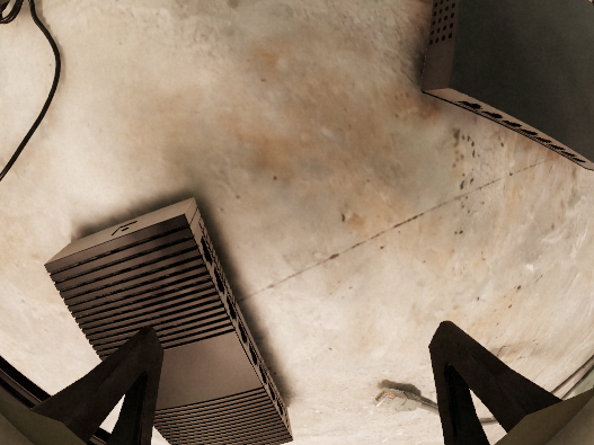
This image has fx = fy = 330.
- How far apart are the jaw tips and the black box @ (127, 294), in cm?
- 6.8 centimeters.
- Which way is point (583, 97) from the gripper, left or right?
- Right.
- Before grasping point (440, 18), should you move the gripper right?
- Yes.
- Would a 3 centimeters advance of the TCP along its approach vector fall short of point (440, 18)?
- Yes.
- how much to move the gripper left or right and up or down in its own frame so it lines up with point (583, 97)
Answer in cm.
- Right by 16.1 centimeters, up by 8.6 centimeters.
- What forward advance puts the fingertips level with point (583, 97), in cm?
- 7.0 centimeters.
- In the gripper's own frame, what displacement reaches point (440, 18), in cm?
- Right by 6.4 centimeters, up by 10.7 centimeters, forward by 7.7 centimeters.
